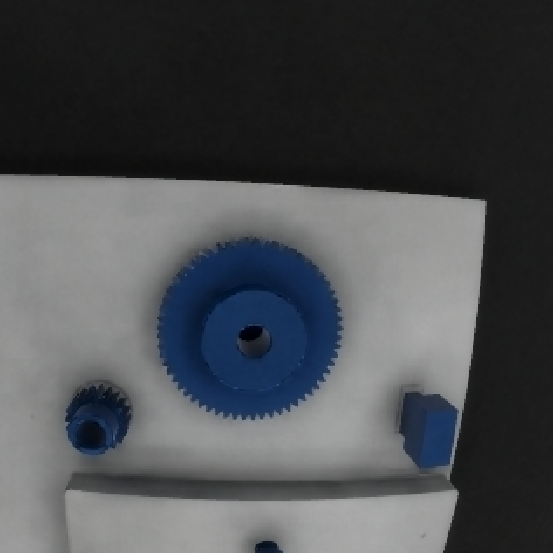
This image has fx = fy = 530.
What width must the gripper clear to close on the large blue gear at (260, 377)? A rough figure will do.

6cm

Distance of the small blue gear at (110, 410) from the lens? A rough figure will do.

17cm

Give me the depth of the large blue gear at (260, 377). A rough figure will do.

16cm

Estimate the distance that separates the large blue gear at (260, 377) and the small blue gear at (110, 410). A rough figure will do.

5cm

